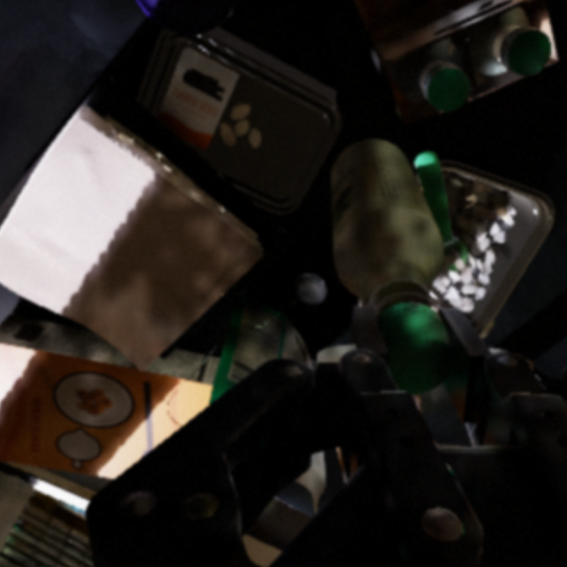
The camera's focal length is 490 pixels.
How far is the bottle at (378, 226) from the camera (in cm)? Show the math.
Real size ≈ 4.4 cm
Opposite edges: (332, 228), (436, 225)
Size in the image = sqrt((436 - 332)^2 + (228 - 225)^2) = 104 px
Distance from the camera = focal length * real size / size in the image = 490 * 4.4 / 104 = 20.7 cm
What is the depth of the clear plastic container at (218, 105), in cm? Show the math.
Real size ≈ 17.6 cm
Opposite edges: (148, 67), (323, 162)
Size in the image = sqrt((323 - 148)^2 + (162 - 67)^2) = 199 px
Distance from the camera = focal length * real size / size in the image = 490 * 17.6 / 199 = 43.3 cm
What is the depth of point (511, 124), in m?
0.472
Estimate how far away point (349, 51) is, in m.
0.434
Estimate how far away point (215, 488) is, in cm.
8.1
